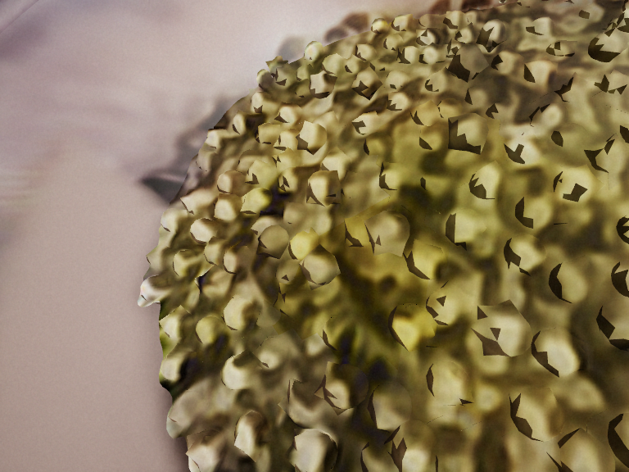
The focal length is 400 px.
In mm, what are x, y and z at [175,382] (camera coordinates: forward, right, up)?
(153, -54, -57)

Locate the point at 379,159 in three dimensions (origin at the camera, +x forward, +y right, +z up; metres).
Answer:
(0.173, 0.028, 0.034)

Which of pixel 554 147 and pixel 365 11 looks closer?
pixel 554 147

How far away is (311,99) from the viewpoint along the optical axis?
0.731ft

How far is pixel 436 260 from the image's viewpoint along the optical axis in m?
0.13

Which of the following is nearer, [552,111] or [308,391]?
[308,391]

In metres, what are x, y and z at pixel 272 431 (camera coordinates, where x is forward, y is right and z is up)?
(0.132, -0.014, -0.065)

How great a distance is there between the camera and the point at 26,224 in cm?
14.4

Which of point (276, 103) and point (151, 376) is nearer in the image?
point (151, 376)

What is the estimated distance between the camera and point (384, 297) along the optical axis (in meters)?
0.14

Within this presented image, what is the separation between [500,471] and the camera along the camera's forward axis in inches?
4.21

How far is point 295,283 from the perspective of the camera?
0.507ft

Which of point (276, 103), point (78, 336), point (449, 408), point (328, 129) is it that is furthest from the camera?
point (276, 103)

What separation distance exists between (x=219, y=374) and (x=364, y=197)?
0.09m

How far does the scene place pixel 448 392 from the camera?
0.11 meters

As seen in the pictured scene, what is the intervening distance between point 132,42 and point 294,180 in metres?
0.10

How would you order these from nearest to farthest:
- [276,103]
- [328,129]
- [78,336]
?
[78,336] → [328,129] → [276,103]

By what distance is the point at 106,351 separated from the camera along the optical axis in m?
0.16

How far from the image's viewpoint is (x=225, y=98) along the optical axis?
224 millimetres

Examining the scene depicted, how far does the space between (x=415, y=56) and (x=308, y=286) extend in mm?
151

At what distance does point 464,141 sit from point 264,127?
0.11m

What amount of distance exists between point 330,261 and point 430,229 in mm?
40

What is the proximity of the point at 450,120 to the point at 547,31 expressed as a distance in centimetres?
12.3
